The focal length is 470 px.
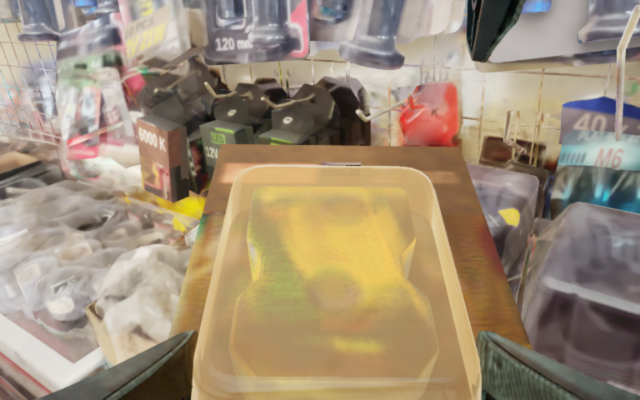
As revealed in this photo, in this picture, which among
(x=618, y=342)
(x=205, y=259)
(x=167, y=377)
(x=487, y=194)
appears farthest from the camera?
(x=487, y=194)

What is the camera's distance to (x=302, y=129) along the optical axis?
46.4 cm

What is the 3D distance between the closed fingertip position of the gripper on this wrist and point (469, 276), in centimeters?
5.1

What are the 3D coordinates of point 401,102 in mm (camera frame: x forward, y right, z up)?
(425, 74, 88)

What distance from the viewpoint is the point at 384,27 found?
0.351m

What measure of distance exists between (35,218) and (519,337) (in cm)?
84.6

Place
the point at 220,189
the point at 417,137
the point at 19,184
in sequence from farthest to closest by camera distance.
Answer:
the point at 19,184
the point at 417,137
the point at 220,189

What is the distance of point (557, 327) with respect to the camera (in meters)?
0.222

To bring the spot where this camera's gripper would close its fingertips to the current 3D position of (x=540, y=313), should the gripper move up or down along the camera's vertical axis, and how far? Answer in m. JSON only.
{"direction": "down", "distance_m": 0.021}

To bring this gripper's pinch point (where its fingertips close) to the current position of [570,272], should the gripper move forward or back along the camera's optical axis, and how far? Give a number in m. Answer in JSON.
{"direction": "forward", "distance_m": 0.127}

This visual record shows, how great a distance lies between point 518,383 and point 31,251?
81.0 cm

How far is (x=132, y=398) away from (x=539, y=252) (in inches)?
10.80

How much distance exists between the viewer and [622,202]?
0.371 meters

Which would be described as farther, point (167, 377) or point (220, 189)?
point (220, 189)

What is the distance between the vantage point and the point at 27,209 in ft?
2.691

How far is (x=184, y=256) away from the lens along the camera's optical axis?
1.971ft

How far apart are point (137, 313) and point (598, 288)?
0.403 meters

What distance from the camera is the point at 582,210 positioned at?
0.890 feet

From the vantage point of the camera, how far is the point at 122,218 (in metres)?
0.803

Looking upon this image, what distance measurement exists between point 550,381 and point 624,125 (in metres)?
0.379

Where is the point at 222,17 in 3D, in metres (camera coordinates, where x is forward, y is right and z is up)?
(0.438, -0.091, 0.171)

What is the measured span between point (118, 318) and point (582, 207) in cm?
42.6

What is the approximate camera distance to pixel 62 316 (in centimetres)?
63.5

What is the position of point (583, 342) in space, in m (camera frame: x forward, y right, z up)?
(0.218, 0.123, -0.066)

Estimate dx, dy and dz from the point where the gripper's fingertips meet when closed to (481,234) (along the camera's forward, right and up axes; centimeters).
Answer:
(4.3, 4.6, 2.3)

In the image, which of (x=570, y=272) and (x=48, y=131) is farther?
(x=48, y=131)

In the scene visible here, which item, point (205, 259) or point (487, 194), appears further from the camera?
point (487, 194)
